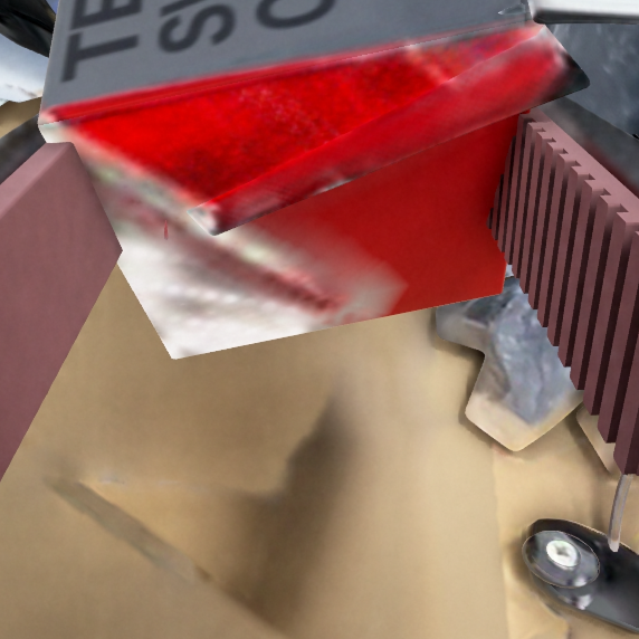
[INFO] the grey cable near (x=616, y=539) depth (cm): 22.8
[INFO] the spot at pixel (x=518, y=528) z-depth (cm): 23.7
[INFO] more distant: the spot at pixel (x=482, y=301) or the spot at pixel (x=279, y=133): spot at pixel (x=482, y=301)
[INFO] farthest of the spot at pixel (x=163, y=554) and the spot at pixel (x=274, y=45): spot at pixel (x=163, y=554)
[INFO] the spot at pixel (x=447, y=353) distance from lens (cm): 25.2
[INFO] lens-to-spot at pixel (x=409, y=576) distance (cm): 23.3
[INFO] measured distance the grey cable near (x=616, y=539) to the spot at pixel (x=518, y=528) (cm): 2.9
